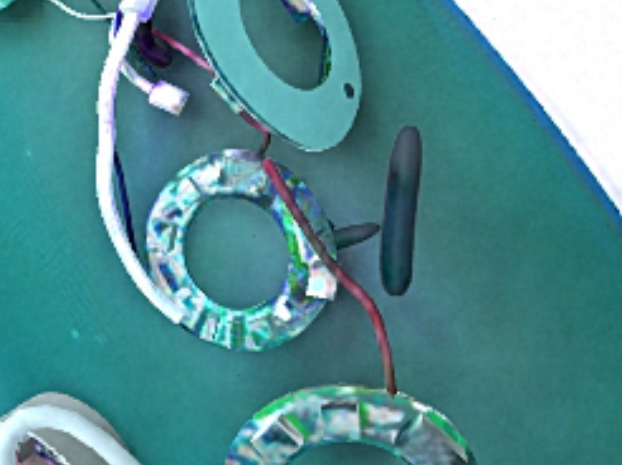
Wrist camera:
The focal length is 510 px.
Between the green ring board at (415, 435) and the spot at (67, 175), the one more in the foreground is the green ring board at (415, 435).
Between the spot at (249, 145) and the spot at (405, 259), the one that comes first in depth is the spot at (405, 259).
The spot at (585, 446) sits 138 millimeters from the camera.
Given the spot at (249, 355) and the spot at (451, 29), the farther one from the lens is the spot at (249, 355).
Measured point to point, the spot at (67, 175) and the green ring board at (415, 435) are 133 millimeters apart.
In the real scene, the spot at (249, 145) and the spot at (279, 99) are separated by 43 millimeters, point to point.
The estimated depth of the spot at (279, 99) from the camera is 104 millimeters.
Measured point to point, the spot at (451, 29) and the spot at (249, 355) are 113 millimeters apart.
